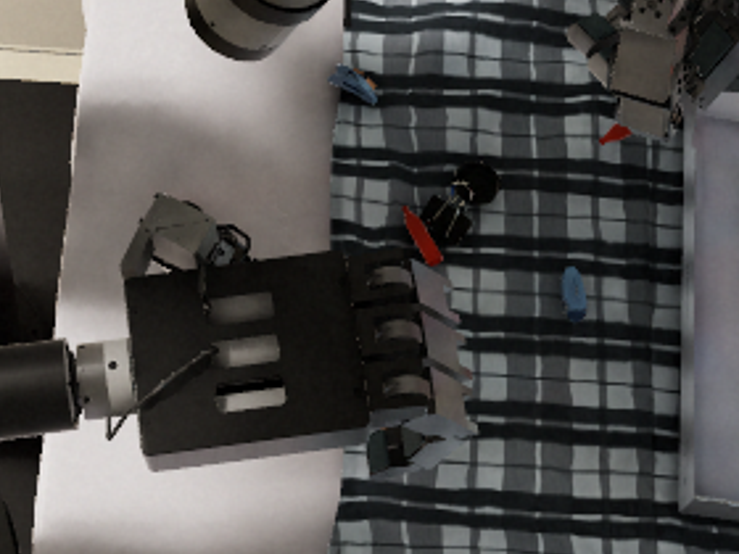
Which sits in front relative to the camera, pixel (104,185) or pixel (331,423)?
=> pixel (331,423)
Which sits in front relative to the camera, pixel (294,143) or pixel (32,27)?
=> pixel (294,143)
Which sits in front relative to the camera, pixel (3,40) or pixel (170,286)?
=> pixel (170,286)
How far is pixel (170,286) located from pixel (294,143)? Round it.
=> 1 foot
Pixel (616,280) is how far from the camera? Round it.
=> 4 feet
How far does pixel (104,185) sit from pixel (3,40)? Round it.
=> 3 feet
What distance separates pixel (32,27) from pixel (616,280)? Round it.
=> 3 feet
